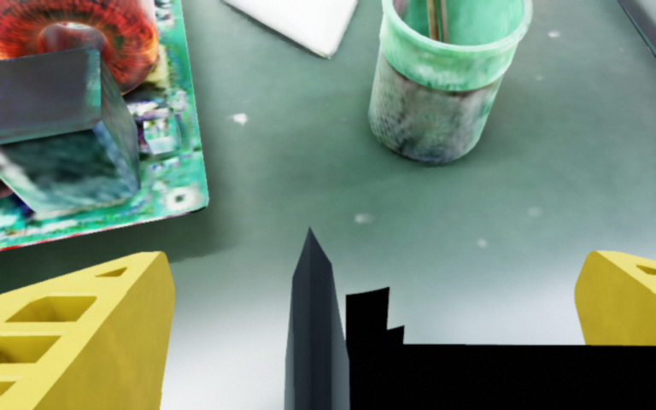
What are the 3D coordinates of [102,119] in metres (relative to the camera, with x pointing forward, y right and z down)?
(0.159, -0.071, -0.027)

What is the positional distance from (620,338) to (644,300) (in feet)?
0.037

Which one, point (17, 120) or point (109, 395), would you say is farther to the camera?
point (17, 120)

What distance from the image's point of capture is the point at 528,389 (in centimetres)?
1.8

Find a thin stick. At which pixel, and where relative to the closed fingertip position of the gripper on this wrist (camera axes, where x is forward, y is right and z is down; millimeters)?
(445, 34), offset (105, 39, -85)

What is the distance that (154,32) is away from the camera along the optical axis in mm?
195

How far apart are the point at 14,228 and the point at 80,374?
143 millimetres

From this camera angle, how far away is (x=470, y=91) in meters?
0.200

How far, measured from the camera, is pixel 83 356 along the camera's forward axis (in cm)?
6.8

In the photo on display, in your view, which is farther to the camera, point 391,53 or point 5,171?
point 391,53

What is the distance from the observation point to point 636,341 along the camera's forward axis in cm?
8.9

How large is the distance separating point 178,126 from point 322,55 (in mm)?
101

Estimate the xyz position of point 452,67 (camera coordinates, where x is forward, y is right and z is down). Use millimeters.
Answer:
(187, 46, -51)

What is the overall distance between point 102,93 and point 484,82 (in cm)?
13.9

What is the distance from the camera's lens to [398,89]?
0.209 meters

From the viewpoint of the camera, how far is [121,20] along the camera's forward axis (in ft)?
0.597

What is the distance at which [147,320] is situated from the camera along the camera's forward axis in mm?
95

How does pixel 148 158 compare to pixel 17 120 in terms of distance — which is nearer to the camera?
pixel 17 120
